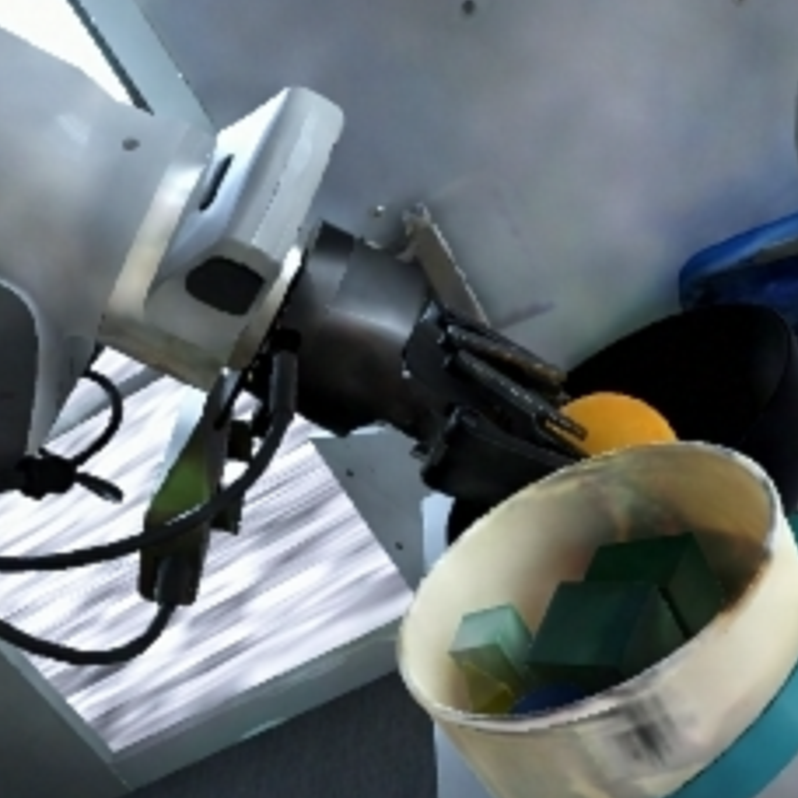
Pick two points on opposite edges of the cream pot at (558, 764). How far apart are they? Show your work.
Actual size ≈ 12.1 cm
Edges: (458, 748), (777, 497)
Apparent size = √((777 − 458)² + (748 − 497)²) = 406 px
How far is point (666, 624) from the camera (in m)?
0.341
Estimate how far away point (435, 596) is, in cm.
37.8
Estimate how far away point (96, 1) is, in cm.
89.5
